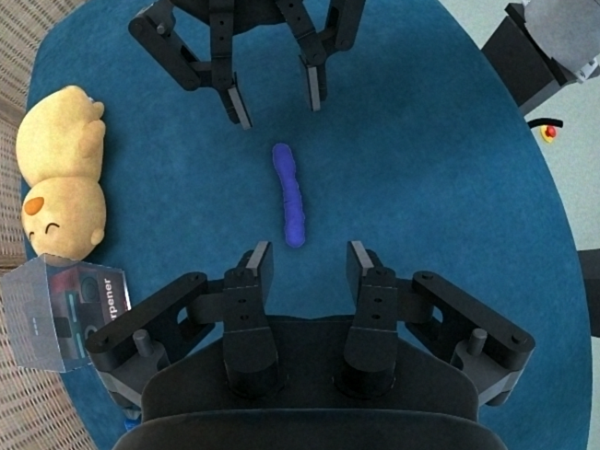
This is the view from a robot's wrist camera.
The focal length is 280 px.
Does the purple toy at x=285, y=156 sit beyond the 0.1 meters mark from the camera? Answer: Yes.
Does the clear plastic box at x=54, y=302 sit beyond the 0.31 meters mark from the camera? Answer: No.
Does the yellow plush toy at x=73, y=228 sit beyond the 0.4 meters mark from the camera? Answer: No.
